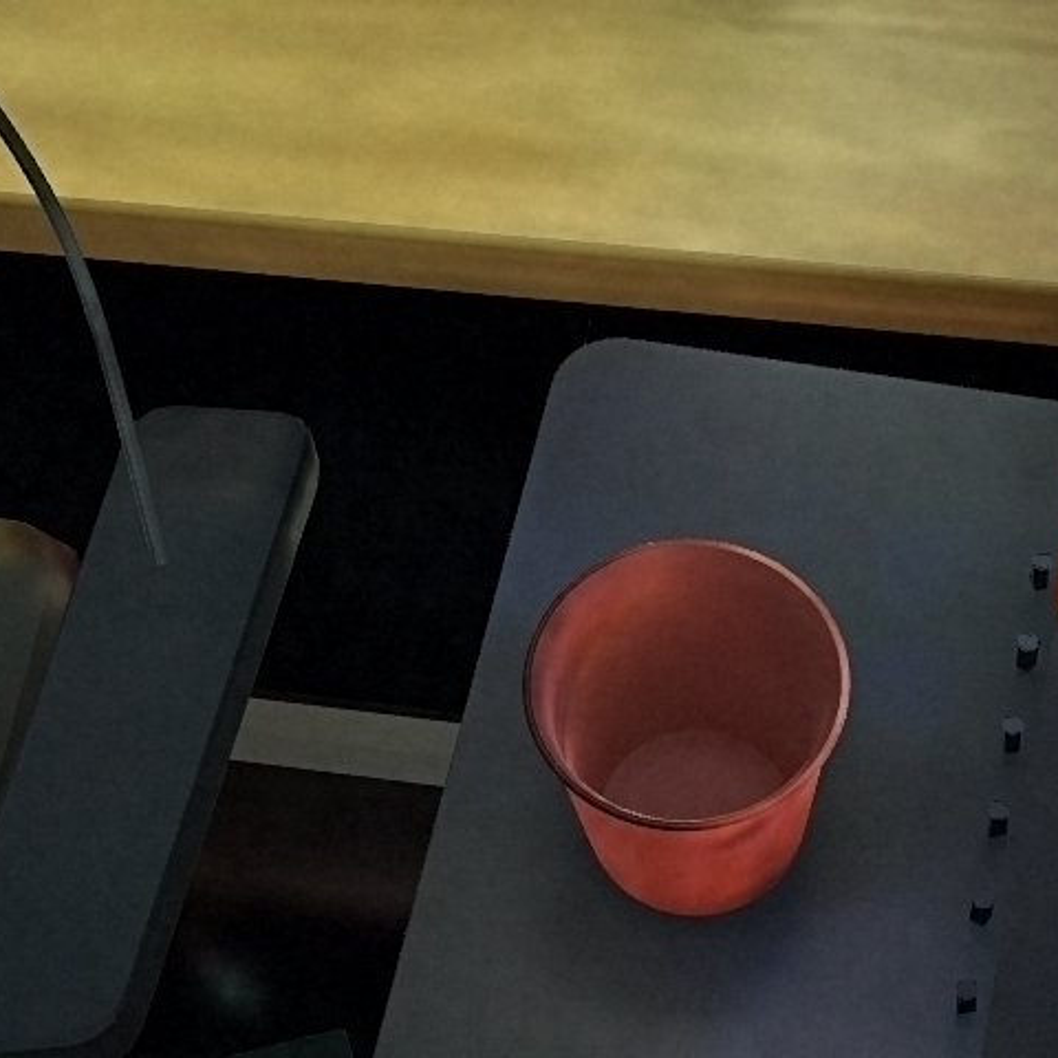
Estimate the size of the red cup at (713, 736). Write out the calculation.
Real span ≈ 9.5 cm
Edges: (614, 555), (786, 868)
Span in the image = √((786 - 614)² + (868 - 555)²) = 357 px
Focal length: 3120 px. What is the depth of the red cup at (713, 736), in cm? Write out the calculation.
Depth = focal length · real span / span in the image = 3120 · 9.5 / 357 = 83.0 cm
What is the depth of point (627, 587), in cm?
79.5
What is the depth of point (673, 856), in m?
0.779
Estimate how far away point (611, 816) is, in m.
0.767
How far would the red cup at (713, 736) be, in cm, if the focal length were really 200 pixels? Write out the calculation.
Depth = focal length · real span / span in the image = 200 · 9.5 / 357 = 5.3 cm
